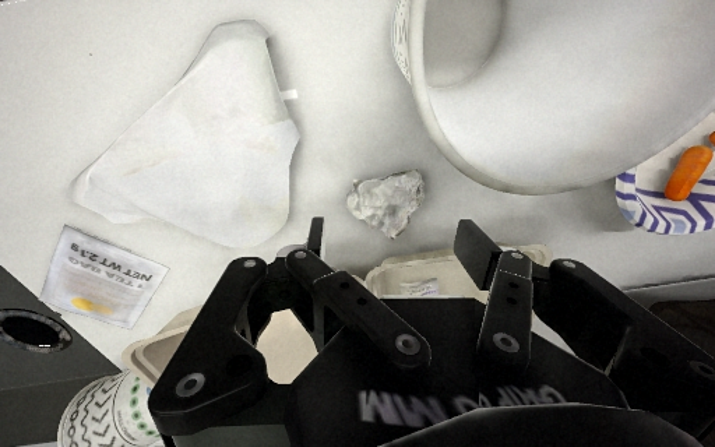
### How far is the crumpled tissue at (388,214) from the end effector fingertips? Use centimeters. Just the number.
3.3

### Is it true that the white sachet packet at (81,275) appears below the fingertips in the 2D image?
yes

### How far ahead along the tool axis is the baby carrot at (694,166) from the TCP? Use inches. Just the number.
1.2

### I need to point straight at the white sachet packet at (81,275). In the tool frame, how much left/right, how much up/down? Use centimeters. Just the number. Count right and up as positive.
(-24.6, -6.8)

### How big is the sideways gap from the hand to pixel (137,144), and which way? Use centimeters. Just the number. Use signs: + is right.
-13.9

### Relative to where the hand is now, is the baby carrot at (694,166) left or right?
right

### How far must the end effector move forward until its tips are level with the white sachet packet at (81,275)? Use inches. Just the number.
2.3

